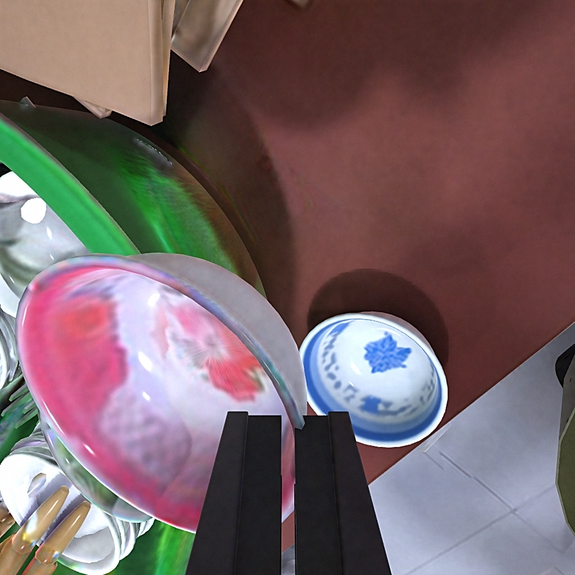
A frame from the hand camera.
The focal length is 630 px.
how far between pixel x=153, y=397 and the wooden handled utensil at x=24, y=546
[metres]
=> Best guess: 0.252 m.
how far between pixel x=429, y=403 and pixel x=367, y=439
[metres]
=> Best guess: 0.043 m.
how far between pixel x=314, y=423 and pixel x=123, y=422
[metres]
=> Best guess: 0.077 m.
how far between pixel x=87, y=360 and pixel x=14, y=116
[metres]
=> Best guess: 0.151 m.
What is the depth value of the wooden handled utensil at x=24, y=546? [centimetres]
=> Somewhere near 38.0 cm.
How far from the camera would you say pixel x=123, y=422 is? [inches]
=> 7.5 in from the camera.
